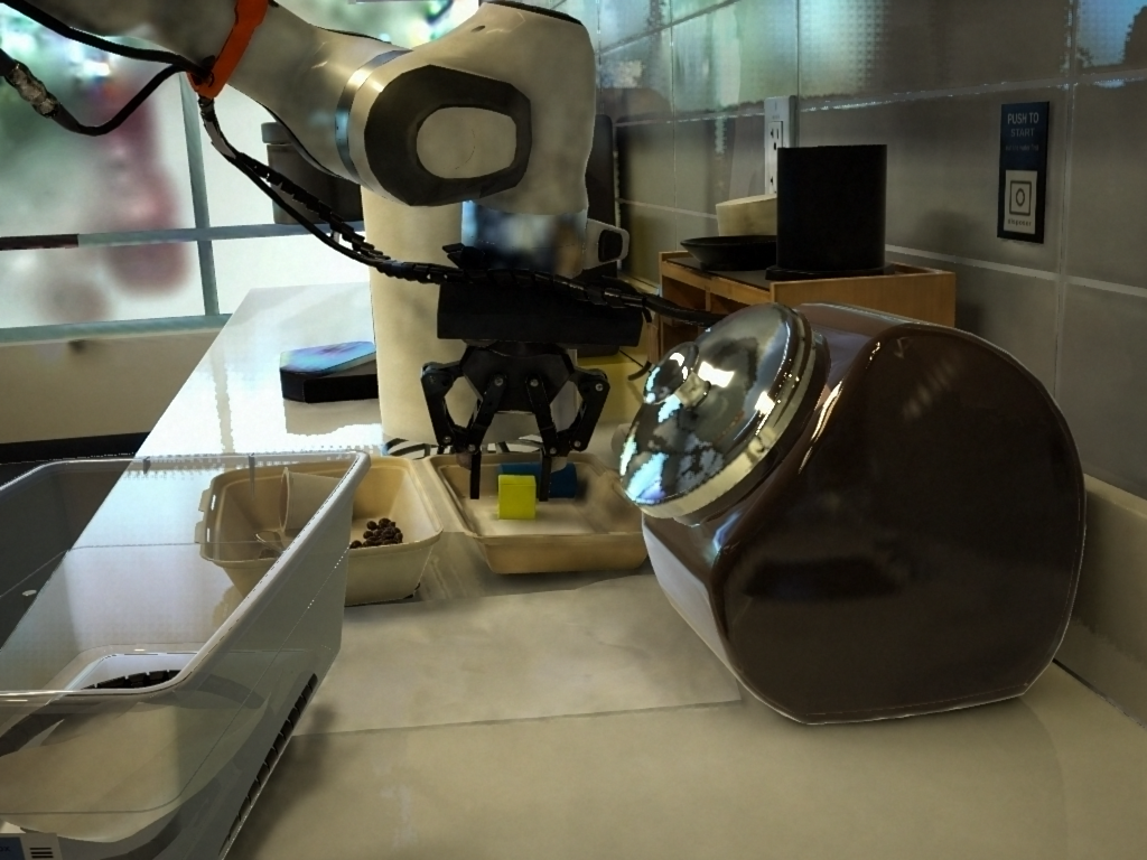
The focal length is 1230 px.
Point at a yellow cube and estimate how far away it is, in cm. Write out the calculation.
Position in the image: (521, 501)
Opposite edges: (516, 476), (516, 519)
Span in pixels = 519 - 476 = 43 px
True span ≈ 3.4 cm
Depth = focal length * true span / span in pixels = 1230 * 3.4 / 43 = 97.3 cm
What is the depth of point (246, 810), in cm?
53.3
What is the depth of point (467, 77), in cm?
75.9
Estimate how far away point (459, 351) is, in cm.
99.5
